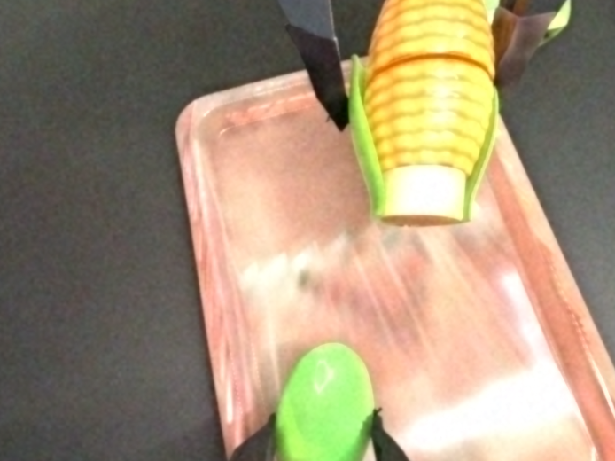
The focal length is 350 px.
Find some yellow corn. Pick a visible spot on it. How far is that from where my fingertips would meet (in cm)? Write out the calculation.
Where the fingertips would meet: pixel (322, 415), depth ≈ 12.3 cm
Yellow corn: pixel (404, 149), depth ≈ 9.5 cm
Ahead = object depth − fingertip depth = 9.5 − 12.3 = -2.8 cm
Right of the fingertips ≈ 2.3 cm
Down from the fingertips ≈ -8.3 cm
Total distance = √(ahead² + right² + down²) = √((-2.8)² + 2.3² + (-8.3)²) = 9.1 cm
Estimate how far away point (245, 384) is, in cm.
13.9
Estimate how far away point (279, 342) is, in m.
0.15
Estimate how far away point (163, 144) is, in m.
0.18
